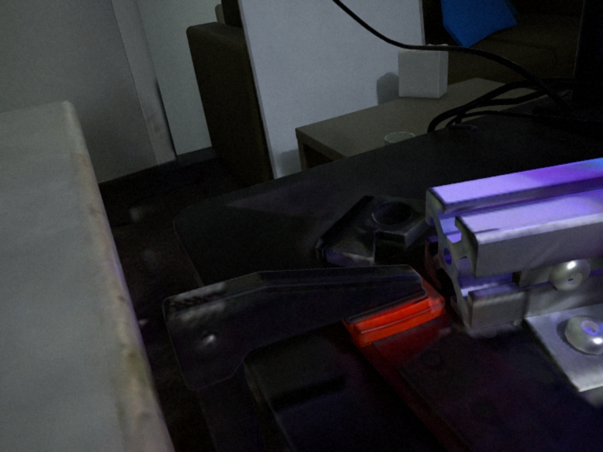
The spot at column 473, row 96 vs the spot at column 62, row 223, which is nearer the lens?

the spot at column 62, row 223

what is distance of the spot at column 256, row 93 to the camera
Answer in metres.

about 1.49 metres

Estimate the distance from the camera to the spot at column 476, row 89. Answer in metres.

about 1.43 metres

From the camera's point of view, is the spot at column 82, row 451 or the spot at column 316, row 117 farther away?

the spot at column 316, row 117

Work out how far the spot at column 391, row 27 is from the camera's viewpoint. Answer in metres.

about 1.58 metres

